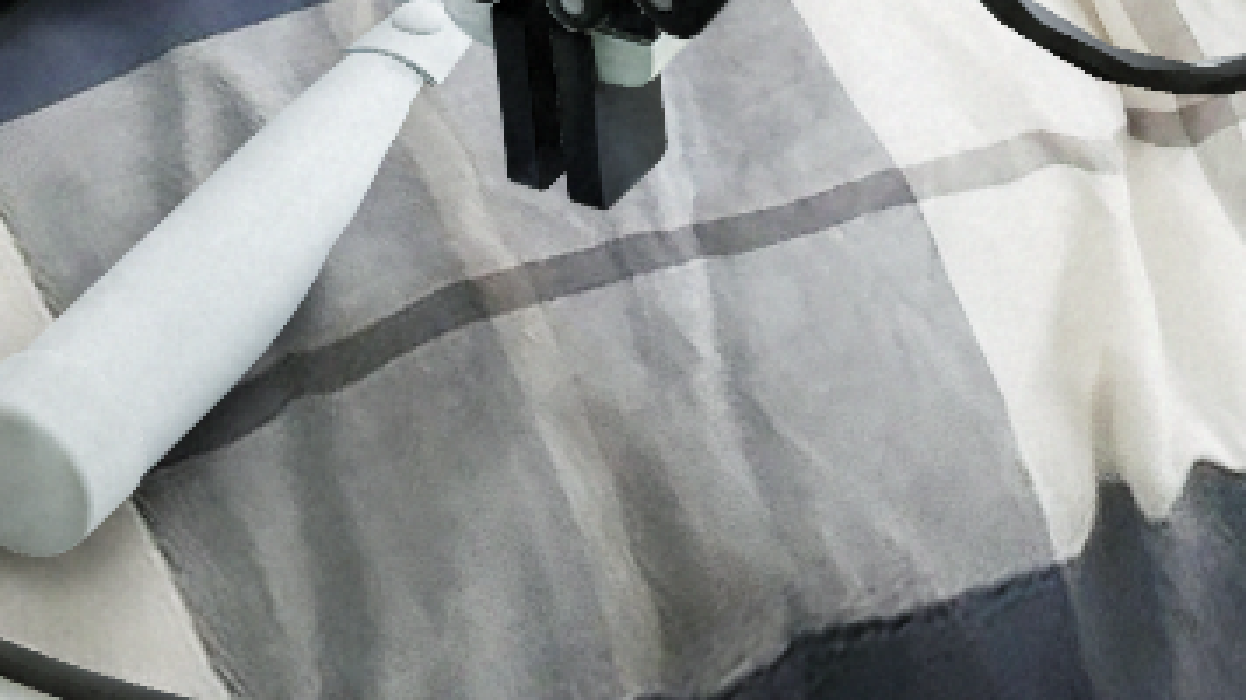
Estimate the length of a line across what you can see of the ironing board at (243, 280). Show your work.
Actual span ≈ 2.8 cm
Edges: (171, 211), (286, 321)
Span in the image = √((286 - 171)² + (321 - 211)²) = 159 px
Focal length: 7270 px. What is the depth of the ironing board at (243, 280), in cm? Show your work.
Distance = focal length × actual span / span in the image = 7270 × 2.8 / 159 = 128.0 cm
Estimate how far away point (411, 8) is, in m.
1.296
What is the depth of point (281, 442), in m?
1.240
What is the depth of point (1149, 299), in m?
1.280
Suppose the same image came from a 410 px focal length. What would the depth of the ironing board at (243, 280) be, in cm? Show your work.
Distance = focal length × actual span / span in the image = 410 × 2.8 / 159 = 7.2 cm
